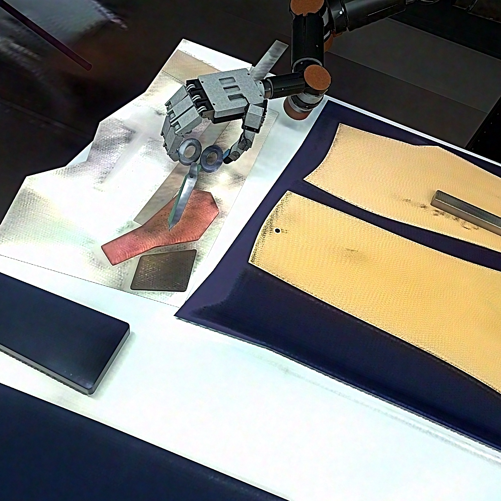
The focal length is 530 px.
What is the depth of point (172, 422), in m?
0.939
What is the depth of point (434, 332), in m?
1.108
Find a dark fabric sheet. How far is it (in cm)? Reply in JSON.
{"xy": [358, 356], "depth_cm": 105.7}
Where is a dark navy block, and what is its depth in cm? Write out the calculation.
Location: (65, 341)
Endpoints: (38, 368), (66, 298)
Span in the image = sqrt((66 - 38)^2 + (368 - 298)^2) = 75 px
Actual span: about 13.5 cm
Depth = focal length * actual span / span in the image = 530 * 13.5 / 75 = 95.4 cm
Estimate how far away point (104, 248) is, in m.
1.093
